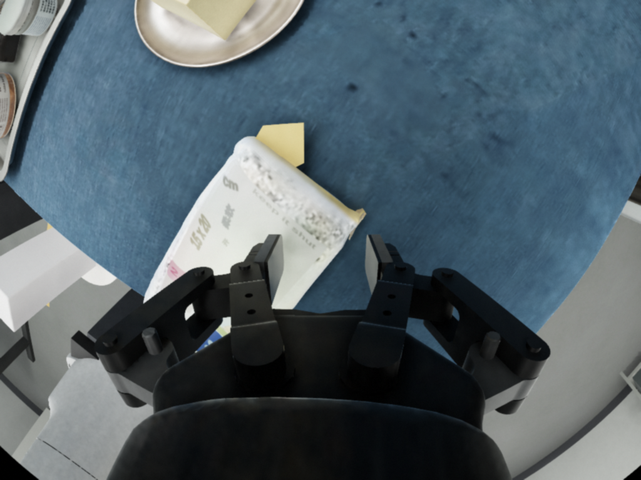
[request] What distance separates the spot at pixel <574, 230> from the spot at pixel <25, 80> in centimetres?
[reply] 58.6 cm
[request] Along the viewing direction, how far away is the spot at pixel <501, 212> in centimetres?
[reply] 21.2 cm
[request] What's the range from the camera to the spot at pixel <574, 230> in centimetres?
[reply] 21.3 cm
